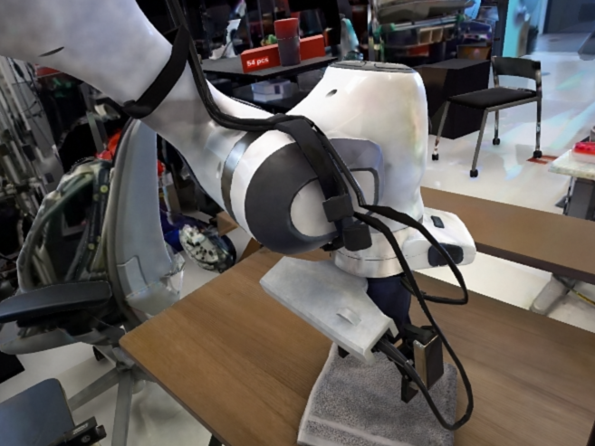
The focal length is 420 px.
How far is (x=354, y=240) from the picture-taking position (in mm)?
264

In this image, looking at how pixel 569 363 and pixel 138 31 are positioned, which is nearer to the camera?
pixel 138 31

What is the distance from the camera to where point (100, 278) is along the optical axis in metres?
1.147

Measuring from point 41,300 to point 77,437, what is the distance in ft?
2.126

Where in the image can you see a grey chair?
(86,312)

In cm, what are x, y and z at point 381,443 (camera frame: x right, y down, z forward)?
(9.7, 25.4, 48.2)

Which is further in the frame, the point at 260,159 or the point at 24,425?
the point at 24,425

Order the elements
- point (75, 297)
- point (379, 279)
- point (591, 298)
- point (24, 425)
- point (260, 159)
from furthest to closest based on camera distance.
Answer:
point (591, 298), point (75, 297), point (24, 425), point (379, 279), point (260, 159)

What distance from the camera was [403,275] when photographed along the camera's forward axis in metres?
0.405

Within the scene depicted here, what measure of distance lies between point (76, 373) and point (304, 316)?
1.609 metres

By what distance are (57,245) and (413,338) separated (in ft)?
3.212

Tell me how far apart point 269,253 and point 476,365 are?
0.461 m

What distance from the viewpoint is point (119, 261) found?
1059 mm

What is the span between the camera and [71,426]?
0.555 m

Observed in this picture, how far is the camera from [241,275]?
0.840m

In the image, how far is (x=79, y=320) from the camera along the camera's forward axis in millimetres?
1051

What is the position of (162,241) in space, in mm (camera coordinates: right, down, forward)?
(-400, 54, 1235)

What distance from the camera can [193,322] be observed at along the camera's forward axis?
728 mm
